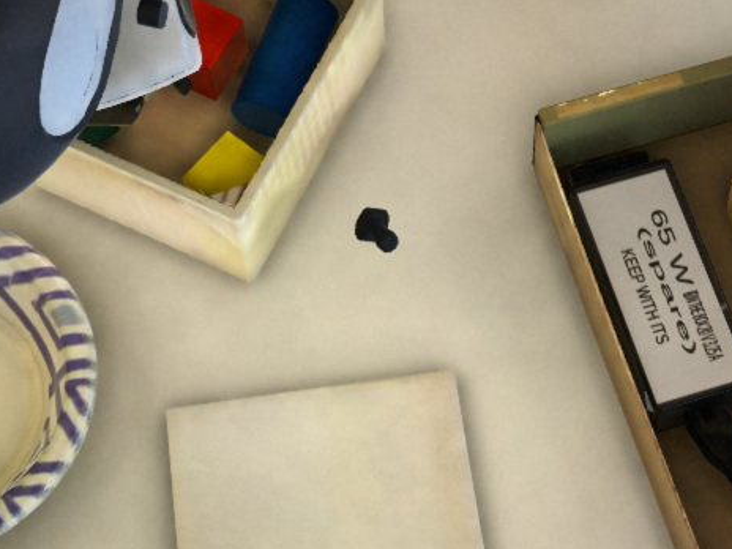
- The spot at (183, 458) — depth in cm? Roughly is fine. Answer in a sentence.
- The spot at (183, 458) lies at roughly 80 cm from the camera.
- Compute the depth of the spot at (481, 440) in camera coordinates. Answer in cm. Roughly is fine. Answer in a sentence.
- The distance from the camera to the spot at (481, 440) is 81 cm.
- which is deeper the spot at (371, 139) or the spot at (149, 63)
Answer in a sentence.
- For the spot at (371, 139) versus the spot at (149, 63), the deeper object is the spot at (371, 139).
